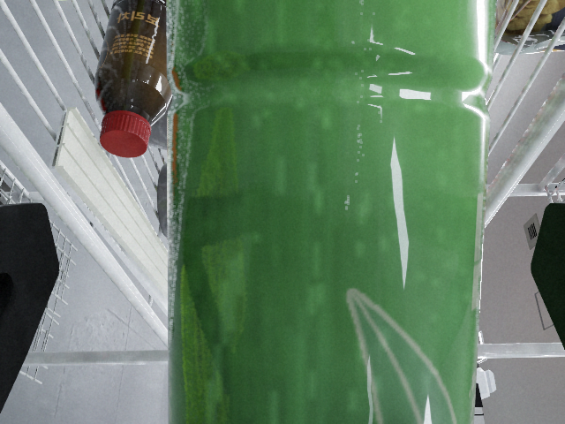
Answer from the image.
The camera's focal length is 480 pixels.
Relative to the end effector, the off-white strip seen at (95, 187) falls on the left.
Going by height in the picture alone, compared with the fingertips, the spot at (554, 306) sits lower.
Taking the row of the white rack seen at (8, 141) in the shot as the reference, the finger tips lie below it.
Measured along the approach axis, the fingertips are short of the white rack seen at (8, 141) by 15 cm.
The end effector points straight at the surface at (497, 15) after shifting 15 cm right and 2 cm up.
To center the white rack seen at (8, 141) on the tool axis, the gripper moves 14 cm left and 3 cm down.
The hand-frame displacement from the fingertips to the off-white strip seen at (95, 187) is 13 cm left, 8 cm down and 22 cm forward.
